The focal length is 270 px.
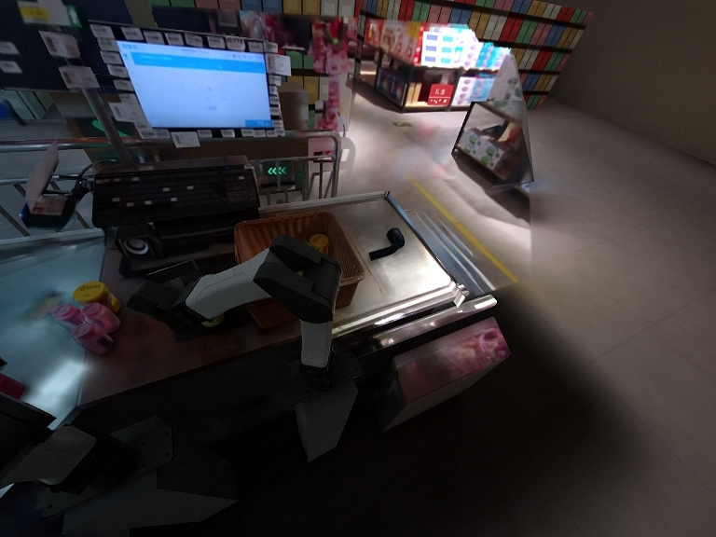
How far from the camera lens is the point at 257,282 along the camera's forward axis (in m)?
0.356

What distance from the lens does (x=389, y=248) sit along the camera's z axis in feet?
3.333

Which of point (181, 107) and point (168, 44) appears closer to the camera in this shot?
point (168, 44)

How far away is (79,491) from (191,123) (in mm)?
791

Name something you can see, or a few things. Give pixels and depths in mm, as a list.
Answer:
- checkout machine [221,85]: 664 mm
- keyboard [114,204]: 684 mm
- black handheld barcode scanner [397,243]: 1034 mm
- pink container [107,323]: 677 mm
- small black speaker [131,244]: 777 mm

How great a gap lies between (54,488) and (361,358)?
92.8 centimetres

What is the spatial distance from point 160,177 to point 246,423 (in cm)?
105.8

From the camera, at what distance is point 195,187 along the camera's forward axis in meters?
0.762

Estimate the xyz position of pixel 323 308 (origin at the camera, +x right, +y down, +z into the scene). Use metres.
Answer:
(-0.049, 0.057, 0.383)

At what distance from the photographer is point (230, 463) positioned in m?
1.150

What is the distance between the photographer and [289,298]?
0.376 metres

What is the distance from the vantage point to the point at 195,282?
0.492m

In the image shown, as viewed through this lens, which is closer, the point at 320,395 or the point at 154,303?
the point at 154,303

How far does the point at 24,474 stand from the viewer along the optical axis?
0.309 metres

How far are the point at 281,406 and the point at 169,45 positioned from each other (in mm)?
1300

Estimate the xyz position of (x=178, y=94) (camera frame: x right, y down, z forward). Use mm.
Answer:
(-432, -418, 643)

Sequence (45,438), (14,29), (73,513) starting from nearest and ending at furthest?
(45,438), (73,513), (14,29)

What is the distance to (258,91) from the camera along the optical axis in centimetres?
70.5
